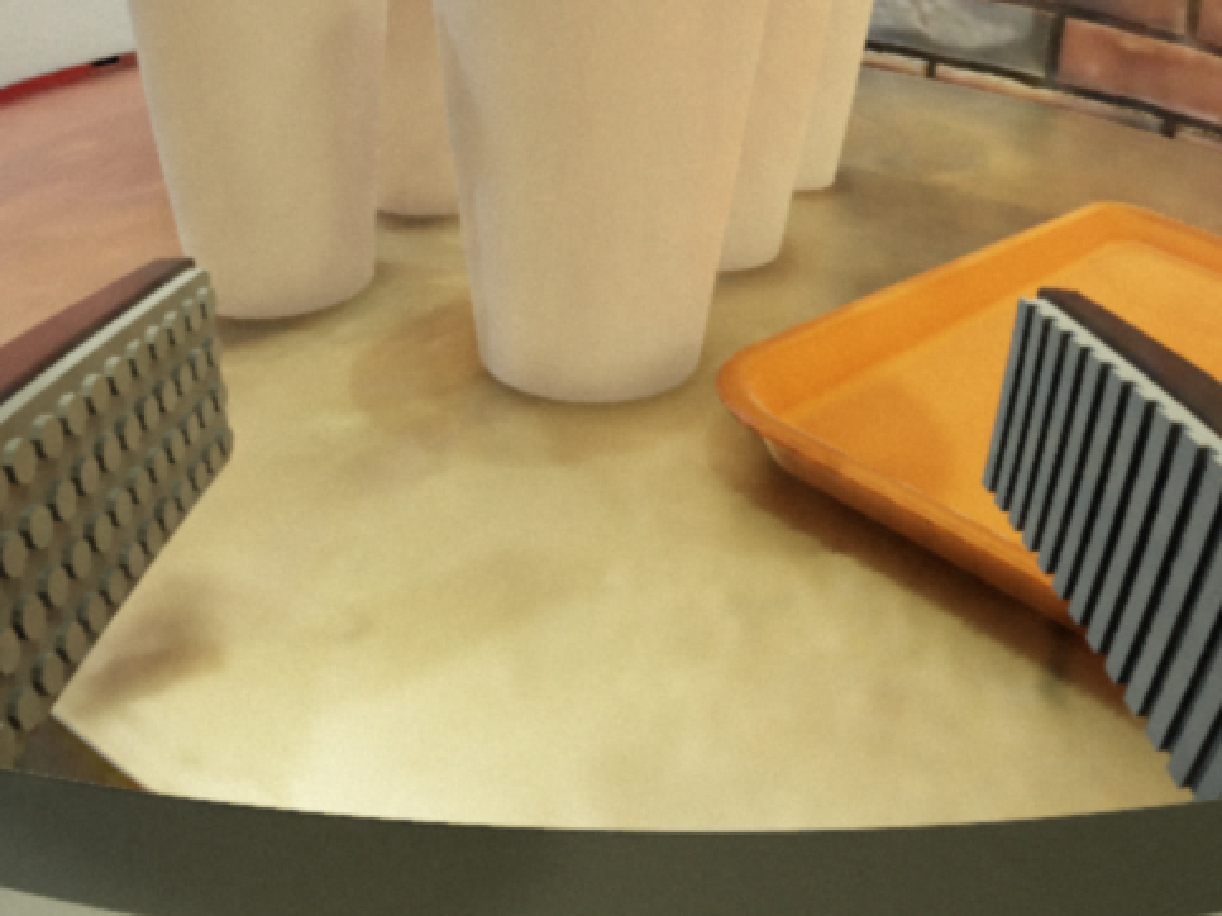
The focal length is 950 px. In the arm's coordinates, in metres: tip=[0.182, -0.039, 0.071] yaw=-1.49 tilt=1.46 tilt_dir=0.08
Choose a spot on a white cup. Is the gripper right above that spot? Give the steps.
White cup: at (621, 201)
Spot straight below the gripper: (597, 738)
Error right in the picture ≈ 0.001 m
Error up in the picture ≈ 0.101 m
Picture right, in the arm's axes = (cos(yaw), sin(yaw)) = (cos(-1.49), sin(-1.49)) = (0.081, -0.997)
Picture up, in the arm's axes = (-sin(yaw), cos(yaw)) = (0.997, 0.081)
Move = error right * picture right + error up * picture up = 0.001 * (0.081, -0.997) + 0.101 * (0.997, 0.081) = (0.101, 0.007) m
New position = tip + move = (0.182, -0.039) + (0.101, 0.007) = (0.283, -0.032) m
Distance to move = sqrt(0.101^2 + 0.007^2) = 0.101 m
Lined up (within 0.02 m)? 0.101 >= 0.02, so no
